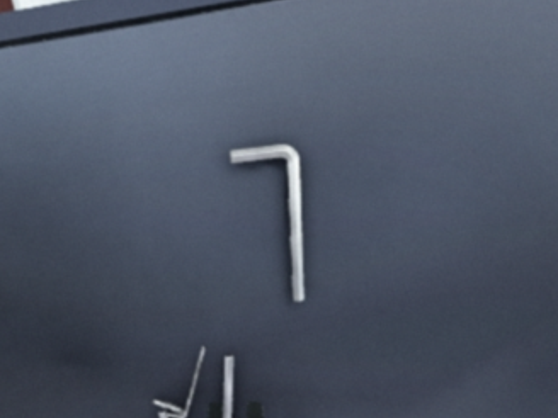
From the camera, how far is the spot at pixel (x=204, y=16), in cm? Answer in a sentence. The spot at pixel (x=204, y=16) sits about 15.8 cm away.
From the camera, how far is the spot at pixel (x=290, y=294), in cm? Answer in a sentence. The spot at pixel (x=290, y=294) sits about 17.6 cm away.
From the camera, how far is the spot at pixel (x=222, y=128), in cm? Answer in a sentence. The spot at pixel (x=222, y=128) sits about 16.3 cm away.
From the camera, how far is the spot at pixel (x=7, y=403), in cm? Answer in a sentence. The spot at pixel (x=7, y=403) sits about 15.5 cm away.
From the camera, how far is the spot at pixel (x=72, y=184), in cm? Answer in a sentence. The spot at pixel (x=72, y=184) sits about 15.3 cm away.
